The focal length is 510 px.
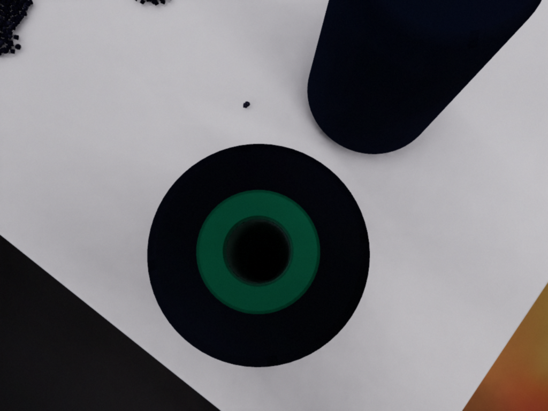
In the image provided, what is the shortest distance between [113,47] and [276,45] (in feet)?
0.265

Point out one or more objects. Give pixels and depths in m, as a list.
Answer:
- black thread cone [268, 270]: 0.230 m

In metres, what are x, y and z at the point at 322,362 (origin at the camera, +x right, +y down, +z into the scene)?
(0.022, 0.071, 0.229)

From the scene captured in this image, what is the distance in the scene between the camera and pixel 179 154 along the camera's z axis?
24.2 cm

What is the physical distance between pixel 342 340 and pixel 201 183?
0.136 metres

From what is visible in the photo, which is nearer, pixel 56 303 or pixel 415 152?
pixel 415 152

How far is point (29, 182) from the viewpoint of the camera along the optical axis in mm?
240

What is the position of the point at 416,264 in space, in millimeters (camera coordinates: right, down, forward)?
(67, 27, 236)

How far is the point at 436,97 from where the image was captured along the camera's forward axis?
0.168m

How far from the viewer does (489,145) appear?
24.4cm

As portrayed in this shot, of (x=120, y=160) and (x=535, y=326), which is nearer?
(x=120, y=160)

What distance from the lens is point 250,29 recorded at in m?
0.252

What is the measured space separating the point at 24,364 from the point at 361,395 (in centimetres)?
85.5

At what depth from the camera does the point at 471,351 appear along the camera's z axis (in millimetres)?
230

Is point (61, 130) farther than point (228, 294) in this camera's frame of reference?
Yes

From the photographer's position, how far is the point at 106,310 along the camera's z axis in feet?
0.760

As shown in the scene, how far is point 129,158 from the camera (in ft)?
0.793

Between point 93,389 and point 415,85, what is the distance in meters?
0.902
